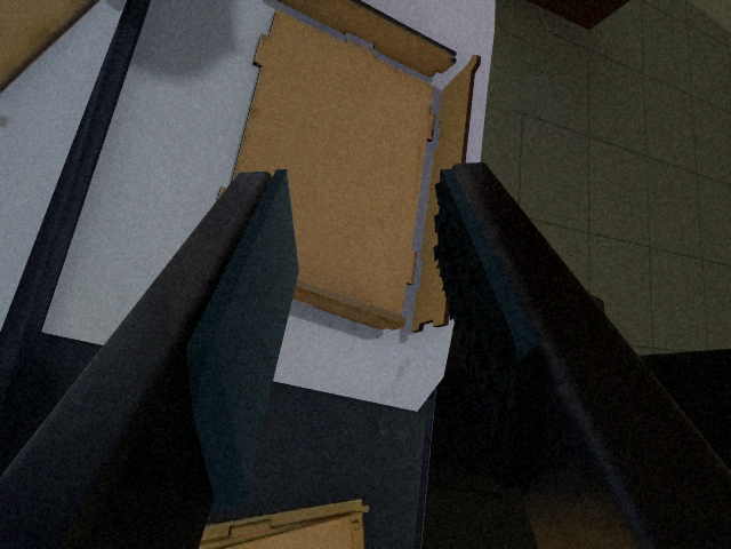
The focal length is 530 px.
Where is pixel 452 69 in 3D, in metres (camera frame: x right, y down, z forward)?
(0.046, -0.108, 0.278)

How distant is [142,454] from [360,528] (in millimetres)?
183

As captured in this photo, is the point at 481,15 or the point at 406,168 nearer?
the point at 406,168

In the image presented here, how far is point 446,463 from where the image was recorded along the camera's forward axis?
704 mm

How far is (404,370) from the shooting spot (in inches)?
9.02

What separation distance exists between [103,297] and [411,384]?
0.416 feet

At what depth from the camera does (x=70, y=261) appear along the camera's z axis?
17.9cm

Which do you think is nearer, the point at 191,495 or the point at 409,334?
the point at 191,495

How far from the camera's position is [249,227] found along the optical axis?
0.069 m

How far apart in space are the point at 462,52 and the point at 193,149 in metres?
0.159

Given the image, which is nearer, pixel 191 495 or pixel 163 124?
pixel 191 495

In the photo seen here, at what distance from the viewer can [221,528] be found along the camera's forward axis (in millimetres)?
183

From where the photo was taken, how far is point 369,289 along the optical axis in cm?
22.6

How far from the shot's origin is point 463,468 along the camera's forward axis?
67.2 cm

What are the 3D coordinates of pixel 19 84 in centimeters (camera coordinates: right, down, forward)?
(-10.2, -5.6, 15.6)

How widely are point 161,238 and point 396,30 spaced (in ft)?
0.463

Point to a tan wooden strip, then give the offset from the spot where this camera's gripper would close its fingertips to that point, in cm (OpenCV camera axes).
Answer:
[375, 321], offset (0.4, 2.9, 12.0)

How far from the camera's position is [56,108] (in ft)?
0.522
